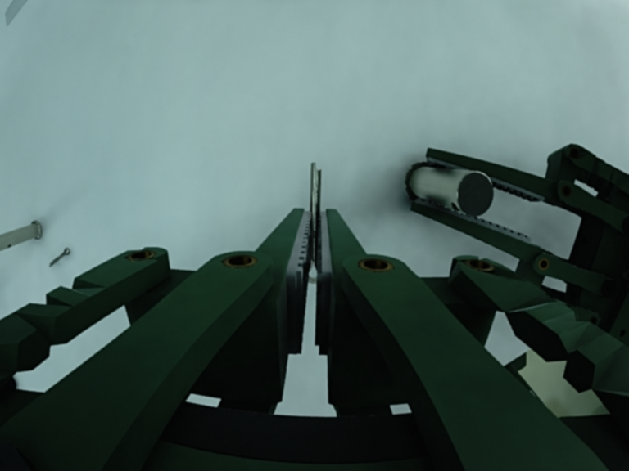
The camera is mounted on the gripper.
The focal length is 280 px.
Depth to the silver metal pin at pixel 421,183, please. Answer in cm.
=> 14.6 cm.
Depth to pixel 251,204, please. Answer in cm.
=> 17.3 cm.
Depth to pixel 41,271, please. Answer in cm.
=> 18.9 cm.
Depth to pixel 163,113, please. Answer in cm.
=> 15.8 cm.
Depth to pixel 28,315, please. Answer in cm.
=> 2.2 cm.
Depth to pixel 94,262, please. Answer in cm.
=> 18.5 cm.
